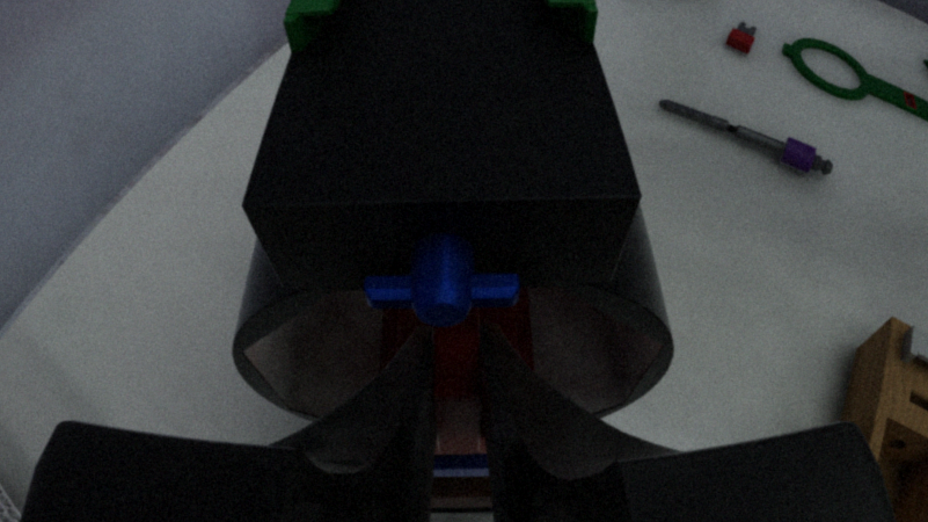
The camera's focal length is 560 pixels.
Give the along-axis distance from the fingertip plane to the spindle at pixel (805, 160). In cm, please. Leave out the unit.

17

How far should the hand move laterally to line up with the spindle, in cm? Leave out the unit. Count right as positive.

24

